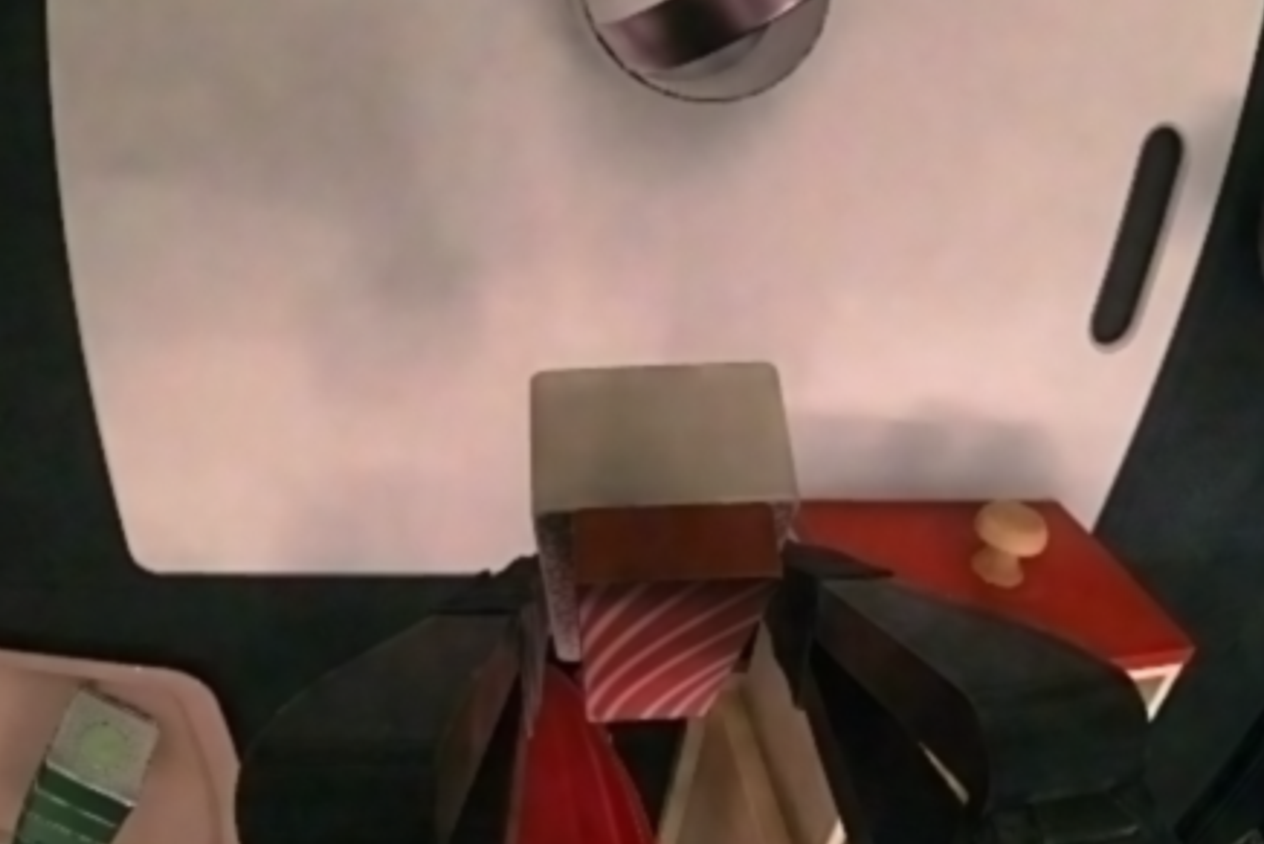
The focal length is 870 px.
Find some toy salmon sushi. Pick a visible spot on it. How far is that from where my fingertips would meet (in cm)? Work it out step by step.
Where the fingertips would meet: at (649, 561), depth ≈ 15.1 cm
Toy salmon sushi: at (659, 567), depth ≈ 10.1 cm
Forward = object depth - fingertip depth = 10.1 - 15.1 = -5.0 cm
Right of the fingertips ≈ -0.2 cm
Down from the fingertips ≈ -0.2 cm
Straight-line distance = √(forward² + right² + down²) = √((-5.0)² + (-0.2)² + (-0.2)²) = 5.0 cm
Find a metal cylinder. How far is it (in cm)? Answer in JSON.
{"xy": [726, 15], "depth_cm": 13.0}
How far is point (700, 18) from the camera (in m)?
0.13
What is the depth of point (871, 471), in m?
0.28
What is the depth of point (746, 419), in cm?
11.1
